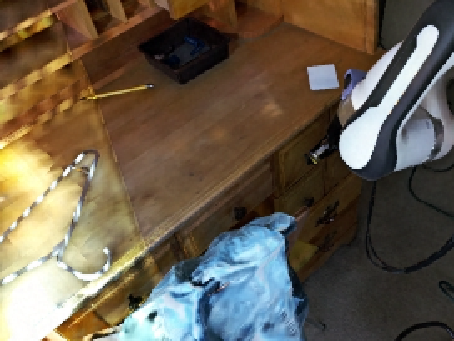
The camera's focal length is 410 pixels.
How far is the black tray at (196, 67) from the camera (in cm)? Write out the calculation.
Real size ~ 17.8 cm
Opposite edges: (155, 68), (218, 30)
Size in the image = sqrt((218 - 155)**2 + (68 - 30)**2) = 74 px
Distance from the camera = focal length * real size / size in the image = 410 * 17.8 / 74 = 98.6 cm
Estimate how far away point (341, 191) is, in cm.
119.6
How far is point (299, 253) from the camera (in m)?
0.972
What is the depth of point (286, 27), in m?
1.049
